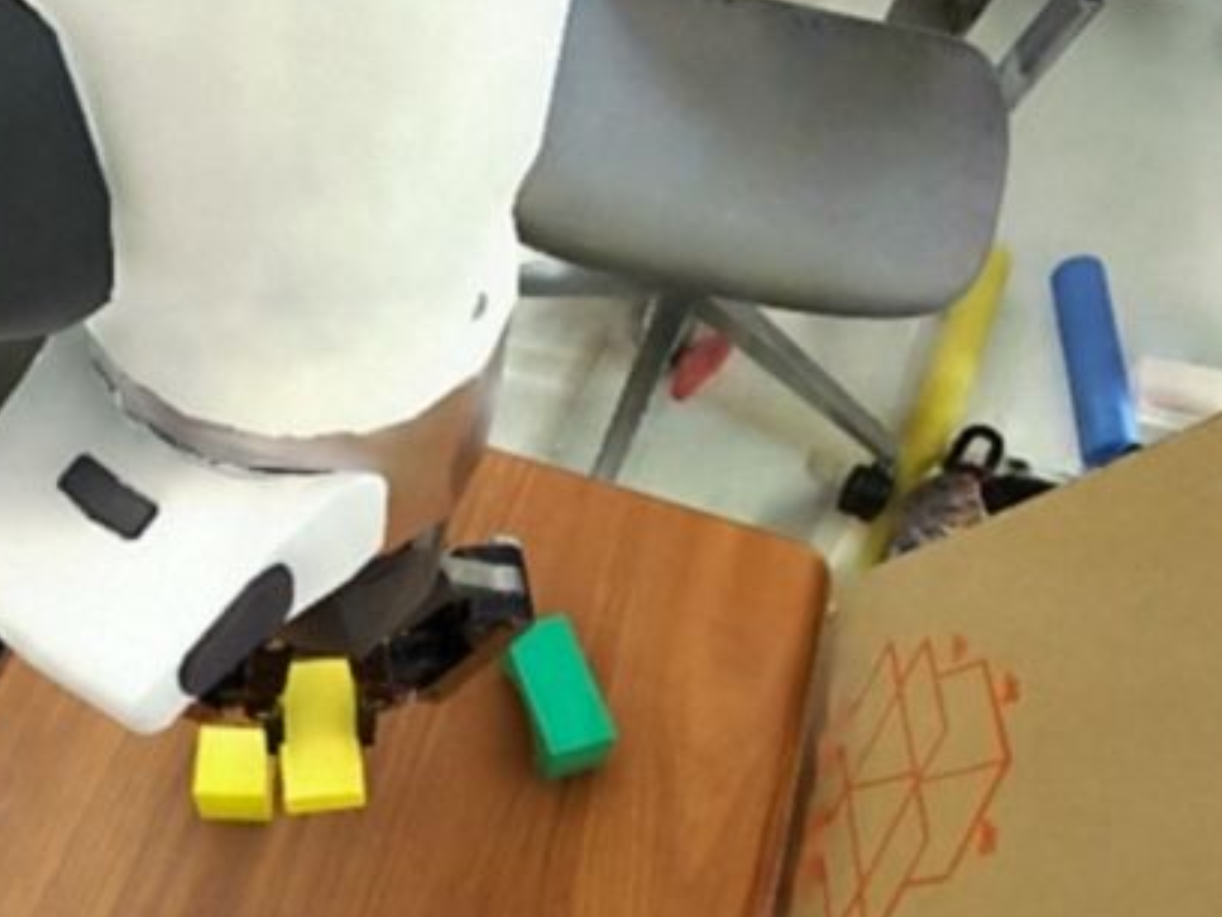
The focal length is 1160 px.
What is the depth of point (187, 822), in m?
0.477
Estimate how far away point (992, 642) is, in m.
0.502
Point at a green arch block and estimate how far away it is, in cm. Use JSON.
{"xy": [558, 663], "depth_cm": 48.8}
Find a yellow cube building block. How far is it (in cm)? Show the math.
Position in the image: (232, 786)
Edge pixels: (231, 817), (237, 728)
Apparent span = √((237 - 231)² + (817 - 728)²) = 89 px
Physical span ≈ 3.6 cm
Depth = focal length · physical span / apparent span = 1160 · 3.6 / 89 = 46.9 cm
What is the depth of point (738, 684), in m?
0.524
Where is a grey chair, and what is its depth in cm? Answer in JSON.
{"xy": [762, 142], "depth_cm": 101.8}
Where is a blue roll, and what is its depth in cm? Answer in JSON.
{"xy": [1076, 325], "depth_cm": 158.9}
